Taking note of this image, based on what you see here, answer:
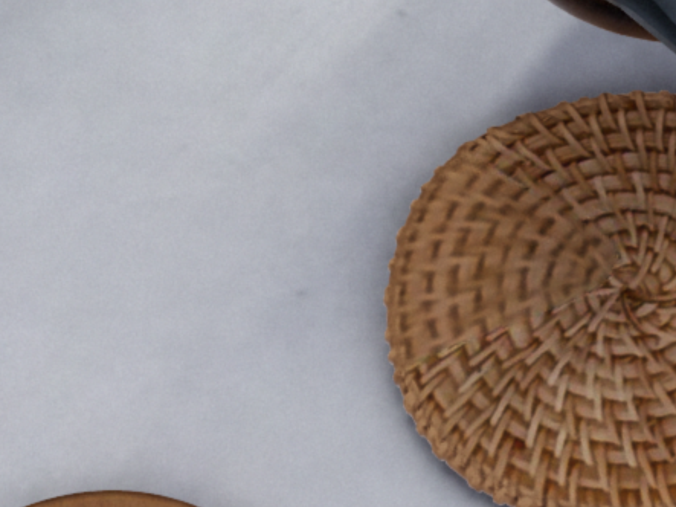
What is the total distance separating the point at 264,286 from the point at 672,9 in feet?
0.413

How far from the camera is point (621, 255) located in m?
0.624

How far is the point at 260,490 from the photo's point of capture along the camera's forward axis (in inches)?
24.34

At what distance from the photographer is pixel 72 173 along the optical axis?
0.658 m

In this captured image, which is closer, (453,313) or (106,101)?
(453,313)

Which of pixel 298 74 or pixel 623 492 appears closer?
pixel 623 492

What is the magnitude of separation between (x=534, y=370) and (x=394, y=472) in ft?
0.116

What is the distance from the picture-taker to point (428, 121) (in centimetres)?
65.2

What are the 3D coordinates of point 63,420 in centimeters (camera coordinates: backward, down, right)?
(-63.2, 3.5, -5.7)

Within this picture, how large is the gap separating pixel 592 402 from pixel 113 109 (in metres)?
0.130

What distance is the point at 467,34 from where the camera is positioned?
661mm

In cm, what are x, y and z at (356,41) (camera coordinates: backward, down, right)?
(-66.4, -4.6, 0.4)

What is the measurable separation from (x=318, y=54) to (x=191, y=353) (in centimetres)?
7.6

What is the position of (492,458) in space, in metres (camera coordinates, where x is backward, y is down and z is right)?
(-0.607, 0.041, 0.031)

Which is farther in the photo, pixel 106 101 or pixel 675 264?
pixel 106 101

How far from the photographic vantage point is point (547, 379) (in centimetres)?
61.3

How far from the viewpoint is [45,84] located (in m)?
0.669

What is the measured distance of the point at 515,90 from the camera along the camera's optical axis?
653 mm

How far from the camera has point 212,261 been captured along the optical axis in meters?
0.644

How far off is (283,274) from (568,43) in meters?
0.081

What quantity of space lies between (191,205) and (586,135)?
8.6cm
